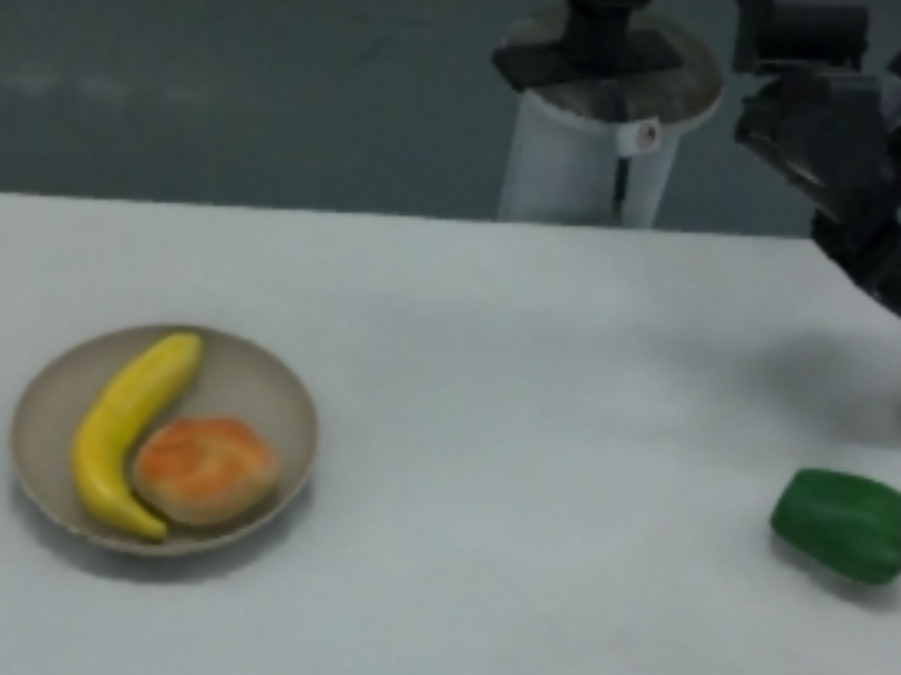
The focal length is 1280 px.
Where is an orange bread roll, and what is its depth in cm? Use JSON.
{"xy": [204, 487], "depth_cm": 88.1}
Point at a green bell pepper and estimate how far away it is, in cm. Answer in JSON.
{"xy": [879, 540], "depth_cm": 88.9}
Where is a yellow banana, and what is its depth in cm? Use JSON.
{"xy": [174, 354], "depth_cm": 96.8}
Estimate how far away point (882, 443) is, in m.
1.031
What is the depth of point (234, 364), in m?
1.006
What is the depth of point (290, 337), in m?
1.051
